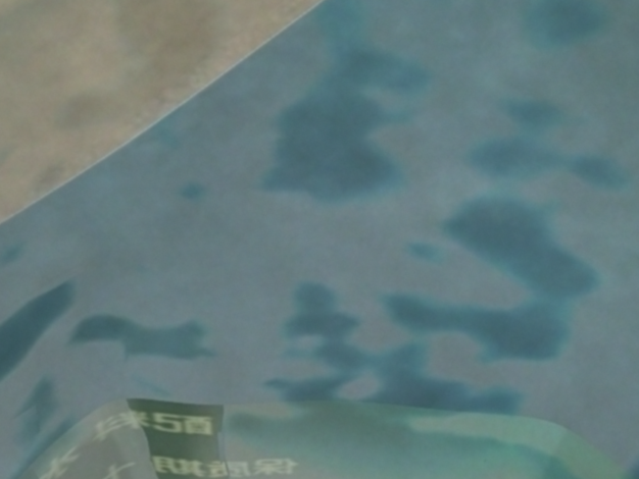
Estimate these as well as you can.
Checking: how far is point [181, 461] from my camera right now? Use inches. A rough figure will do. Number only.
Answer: 4
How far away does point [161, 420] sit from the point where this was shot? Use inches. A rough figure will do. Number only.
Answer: 4
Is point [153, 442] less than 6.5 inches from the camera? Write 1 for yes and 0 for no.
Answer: 1
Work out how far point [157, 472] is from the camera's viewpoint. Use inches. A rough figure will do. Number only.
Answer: 4
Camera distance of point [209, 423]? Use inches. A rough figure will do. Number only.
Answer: 4
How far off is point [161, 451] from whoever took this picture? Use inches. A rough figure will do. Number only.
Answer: 4
